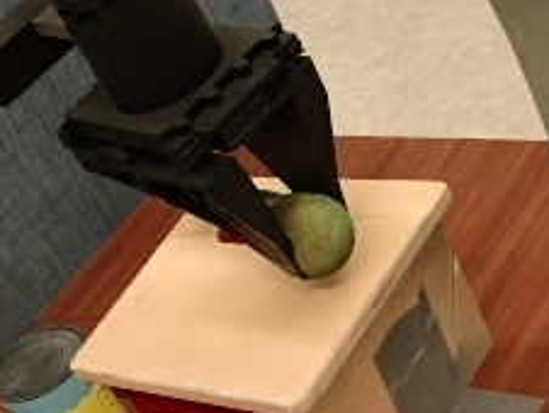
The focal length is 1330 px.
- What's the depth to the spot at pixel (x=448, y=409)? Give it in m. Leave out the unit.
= 0.679
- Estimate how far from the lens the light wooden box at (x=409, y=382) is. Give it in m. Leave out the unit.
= 0.650
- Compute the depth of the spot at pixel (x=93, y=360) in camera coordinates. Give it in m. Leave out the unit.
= 0.663
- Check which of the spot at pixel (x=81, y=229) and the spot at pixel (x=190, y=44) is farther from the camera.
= spot at pixel (x=81, y=229)
